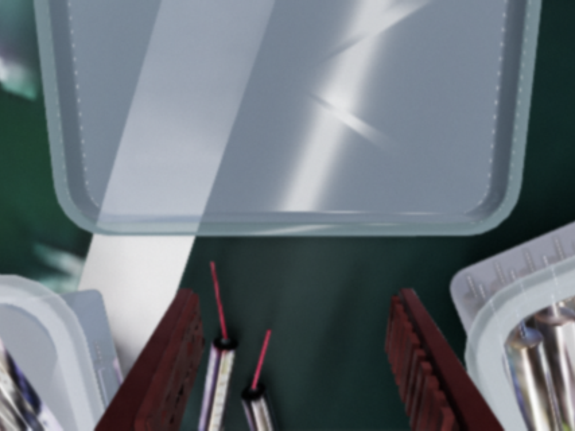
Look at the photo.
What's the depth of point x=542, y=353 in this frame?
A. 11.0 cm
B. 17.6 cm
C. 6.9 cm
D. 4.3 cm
A. 11.0 cm
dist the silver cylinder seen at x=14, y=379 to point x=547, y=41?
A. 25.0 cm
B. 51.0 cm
A. 25.0 cm
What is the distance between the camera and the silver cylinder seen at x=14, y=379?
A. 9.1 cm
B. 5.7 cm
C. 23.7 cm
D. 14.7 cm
D. 14.7 cm
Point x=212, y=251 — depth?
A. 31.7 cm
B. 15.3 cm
B. 15.3 cm
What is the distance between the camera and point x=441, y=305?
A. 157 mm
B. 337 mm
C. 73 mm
A. 157 mm
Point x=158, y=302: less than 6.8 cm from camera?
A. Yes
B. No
B. No
